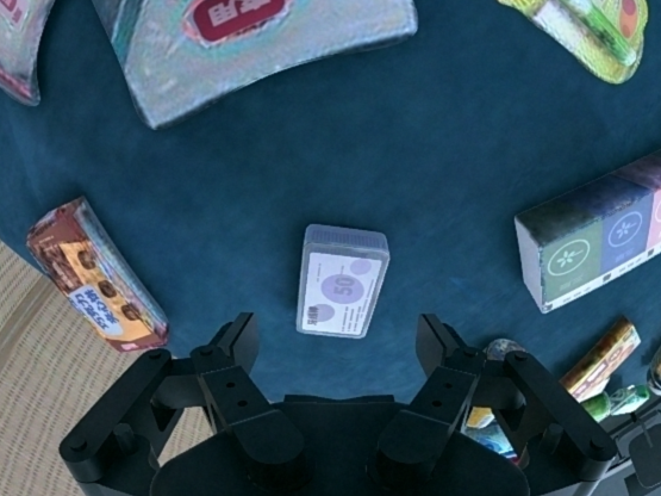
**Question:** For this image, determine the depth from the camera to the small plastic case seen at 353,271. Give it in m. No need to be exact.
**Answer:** It's about 0.22 meters away.

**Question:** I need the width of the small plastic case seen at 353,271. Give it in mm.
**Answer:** Maybe 57 millimeters.

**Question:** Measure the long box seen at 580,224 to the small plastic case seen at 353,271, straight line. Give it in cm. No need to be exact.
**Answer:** Estimated: 16 centimeters.

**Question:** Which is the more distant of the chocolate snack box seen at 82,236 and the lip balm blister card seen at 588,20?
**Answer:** The chocolate snack box is the farther one.

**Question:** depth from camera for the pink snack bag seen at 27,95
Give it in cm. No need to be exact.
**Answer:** I'd say 13 centimeters.

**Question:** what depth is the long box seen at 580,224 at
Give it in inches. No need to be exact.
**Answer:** Approximately 7 inches.

